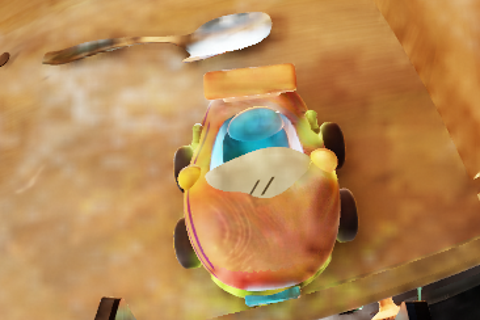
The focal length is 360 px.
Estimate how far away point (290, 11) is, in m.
0.274
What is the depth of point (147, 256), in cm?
20.3
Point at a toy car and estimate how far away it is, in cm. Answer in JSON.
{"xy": [262, 248], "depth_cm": 14.6}
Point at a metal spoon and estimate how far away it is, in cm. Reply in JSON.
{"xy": [200, 45], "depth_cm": 25.6}
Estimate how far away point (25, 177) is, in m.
0.221
